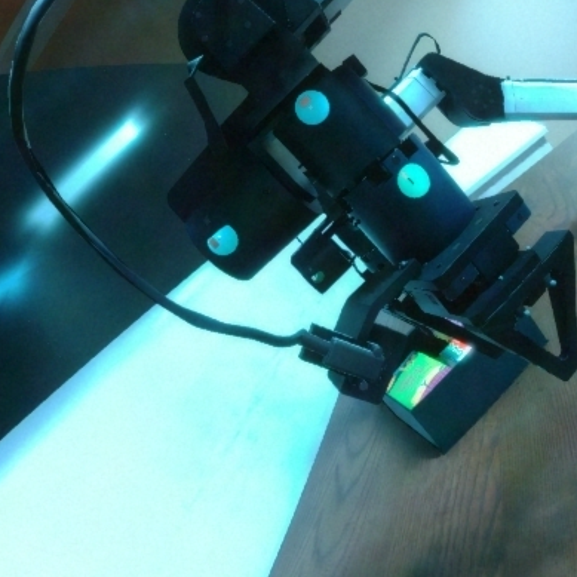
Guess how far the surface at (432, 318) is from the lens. 31.3 cm
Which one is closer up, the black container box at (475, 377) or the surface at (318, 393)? the black container box at (475, 377)
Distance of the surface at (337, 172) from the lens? 24.5 cm
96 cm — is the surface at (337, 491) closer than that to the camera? yes
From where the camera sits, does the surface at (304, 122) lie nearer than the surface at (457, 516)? yes
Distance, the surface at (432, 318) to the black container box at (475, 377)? 30.4 cm
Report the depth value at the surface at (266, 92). 23.2 cm
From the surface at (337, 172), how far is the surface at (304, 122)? 3.0 cm
